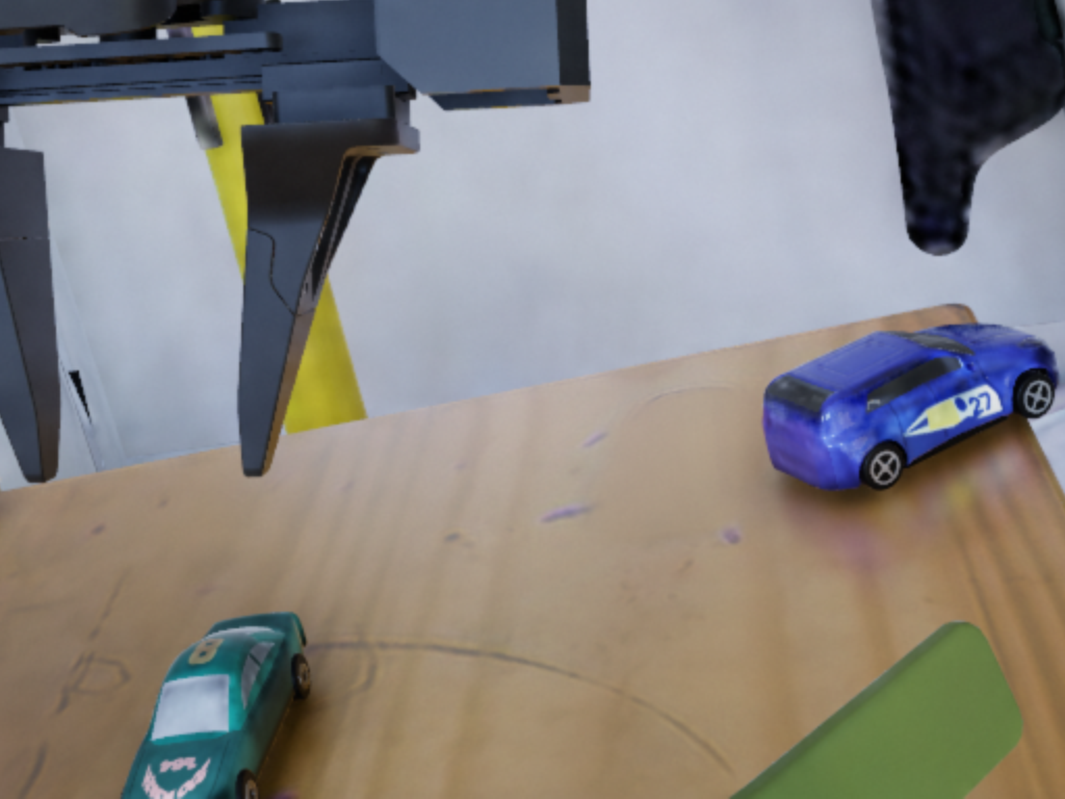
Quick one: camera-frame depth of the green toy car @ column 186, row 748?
0.350 metres or so.
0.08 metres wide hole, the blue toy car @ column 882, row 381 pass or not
yes
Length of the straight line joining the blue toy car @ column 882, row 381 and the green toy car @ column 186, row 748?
Estimated: 0.172 metres.
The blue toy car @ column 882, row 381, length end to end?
Looks like 0.068 metres.
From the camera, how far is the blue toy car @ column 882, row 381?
Its depth is about 0.404 metres.
